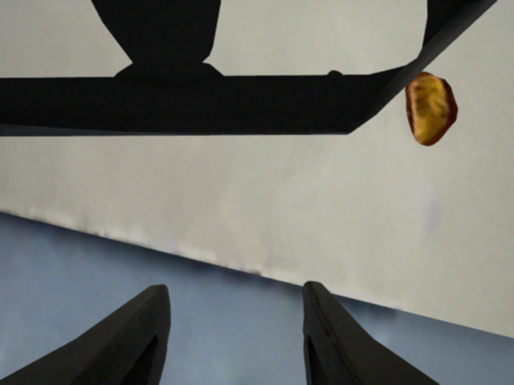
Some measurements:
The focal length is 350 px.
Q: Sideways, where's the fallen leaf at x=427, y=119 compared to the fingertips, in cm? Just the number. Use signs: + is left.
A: -8.8
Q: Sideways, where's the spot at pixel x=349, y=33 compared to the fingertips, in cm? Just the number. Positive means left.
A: -5.4
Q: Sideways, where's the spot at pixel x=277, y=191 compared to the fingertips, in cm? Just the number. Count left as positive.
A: -1.6
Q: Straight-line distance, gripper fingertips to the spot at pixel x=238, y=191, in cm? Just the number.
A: 6.8
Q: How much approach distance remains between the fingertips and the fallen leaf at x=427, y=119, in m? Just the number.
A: 0.085
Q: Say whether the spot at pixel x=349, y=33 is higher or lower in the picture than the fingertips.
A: higher
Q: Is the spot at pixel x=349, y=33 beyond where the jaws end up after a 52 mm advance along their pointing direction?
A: yes
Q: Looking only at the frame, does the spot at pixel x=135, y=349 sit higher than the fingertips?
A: no
